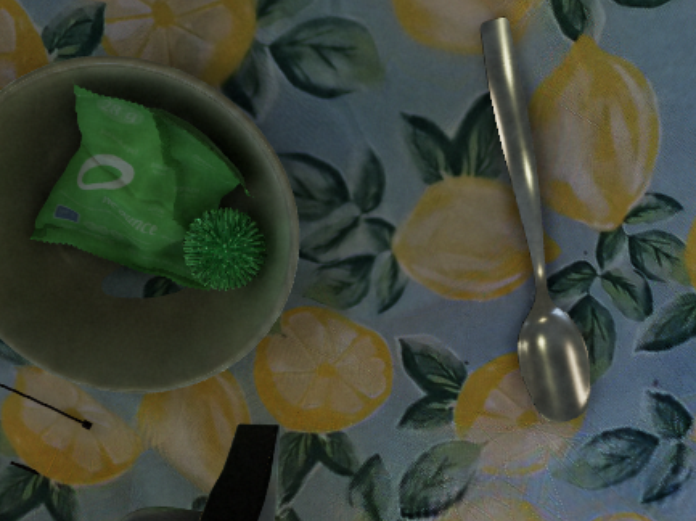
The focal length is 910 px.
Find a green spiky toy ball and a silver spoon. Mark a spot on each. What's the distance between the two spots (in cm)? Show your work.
Green spiky toy ball: pixel (204, 246), depth ≈ 41.4 cm
Silver spoon: pixel (547, 333), depth ≈ 48.6 cm
Offset across the image ≈ 17.3 cm
Depth offset = 48.6 − 41.4 = 7.2 cm
Total distance = √(offset across the image² + depth offset²) = √(17.3² + 7.2²) = 18.7 cm
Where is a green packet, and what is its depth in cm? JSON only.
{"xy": [139, 187], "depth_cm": 40.0}
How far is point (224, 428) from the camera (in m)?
0.486
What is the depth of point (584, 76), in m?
0.436
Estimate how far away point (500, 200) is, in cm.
45.7
